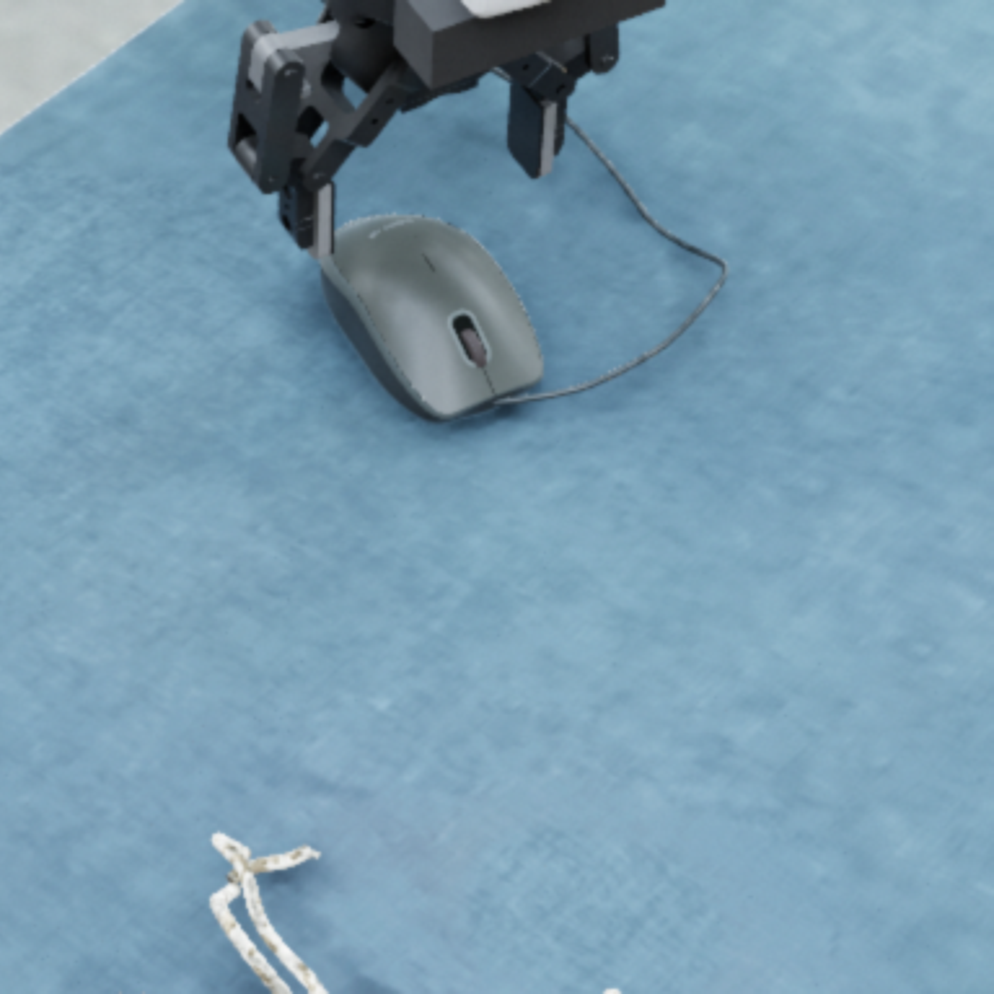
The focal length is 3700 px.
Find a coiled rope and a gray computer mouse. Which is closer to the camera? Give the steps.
Coiled rope: at (218, 904), depth ≈ 117.6 cm
Gray computer mouse: at (418, 335), depth ≈ 137.7 cm
Compare the depths: 117.6 < 137.7
Closer: coiled rope
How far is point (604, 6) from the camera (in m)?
1.222
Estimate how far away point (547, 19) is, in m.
1.212
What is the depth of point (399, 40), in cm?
121.6
